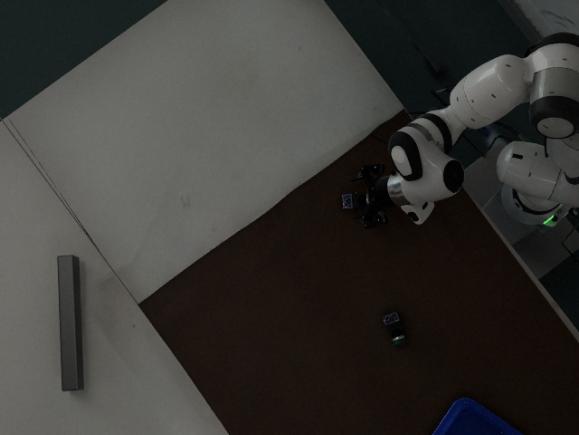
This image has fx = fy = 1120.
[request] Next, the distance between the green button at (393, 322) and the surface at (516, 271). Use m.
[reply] About 0.32 m, straight-line.
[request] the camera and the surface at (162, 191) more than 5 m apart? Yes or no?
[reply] no
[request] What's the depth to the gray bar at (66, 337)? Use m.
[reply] 2.65 m, roughly.
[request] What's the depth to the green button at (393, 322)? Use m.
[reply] 2.65 m or so.
